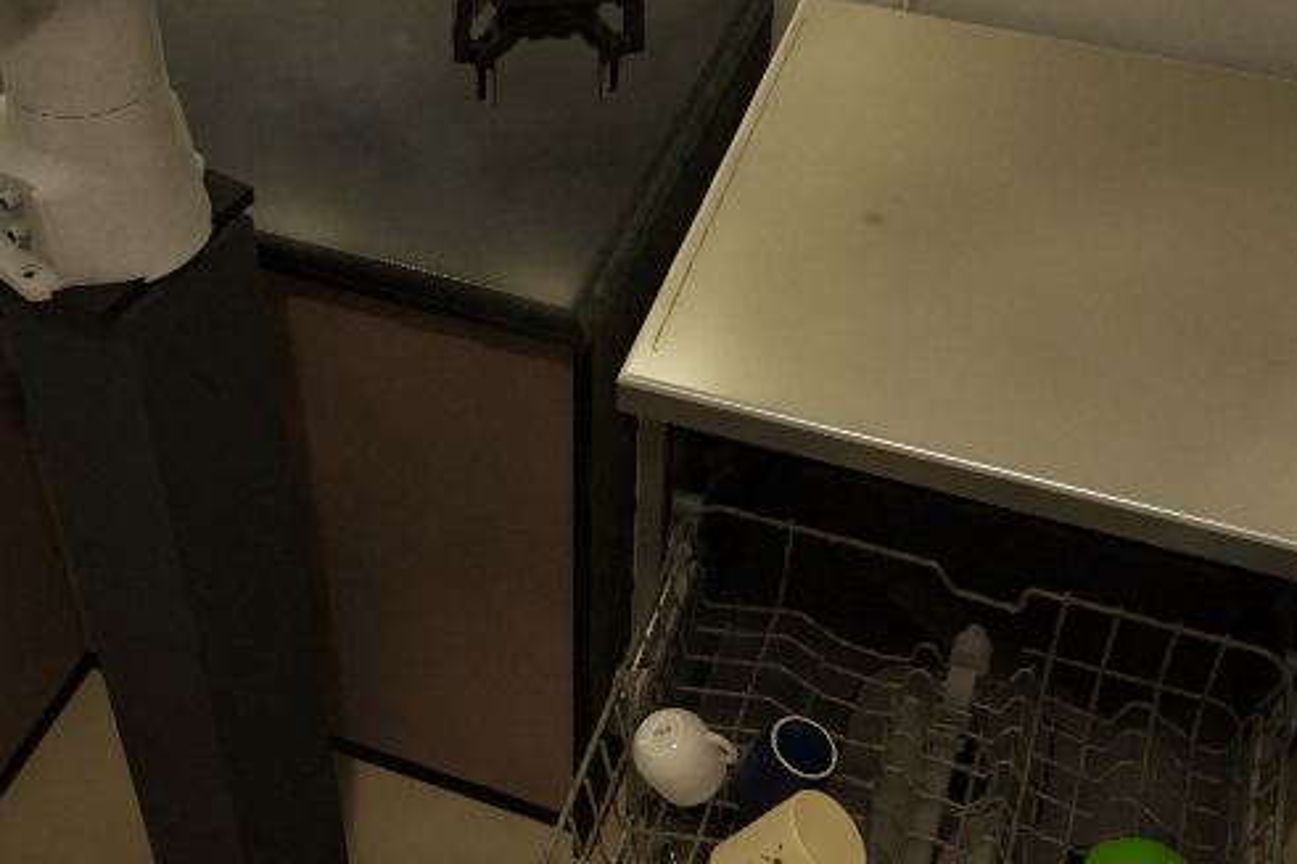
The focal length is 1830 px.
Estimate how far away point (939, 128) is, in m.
1.665
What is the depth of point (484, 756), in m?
2.003
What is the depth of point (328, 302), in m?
1.627
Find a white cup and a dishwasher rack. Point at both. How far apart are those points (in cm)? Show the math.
White cup: at (674, 767), depth: about 147.8 cm
Dishwasher rack: at (902, 812), depth: about 155.0 cm
Difference in the image plane: about 20.6 cm
Depth difference = 155.0 - 147.8 = 7.2 cm
Total distance = sqrt(difference in the image plane^2 + depth difference^2) = sqrt(20.6^2 + 7.2^2) = 21.8 cm
